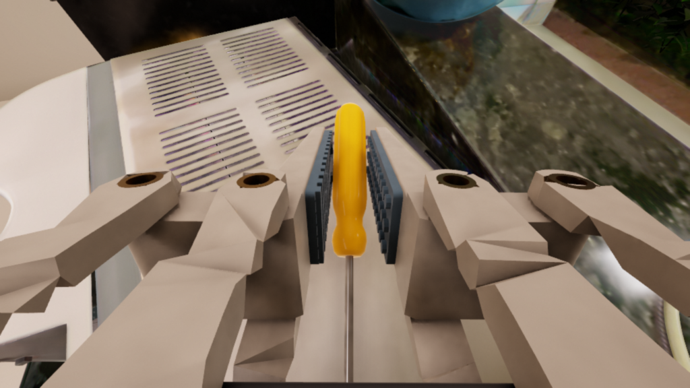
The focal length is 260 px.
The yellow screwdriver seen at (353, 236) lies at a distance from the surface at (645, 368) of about 0.074 m.
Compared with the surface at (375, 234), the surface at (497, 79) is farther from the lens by 0.183 m.
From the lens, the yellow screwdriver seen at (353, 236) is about 0.088 m away.
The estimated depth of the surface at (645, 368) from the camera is 0.016 m.
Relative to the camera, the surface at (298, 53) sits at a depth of 0.244 m.
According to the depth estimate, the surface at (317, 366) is 0.109 m from the camera.
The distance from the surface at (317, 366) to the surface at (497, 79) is 0.369 m.
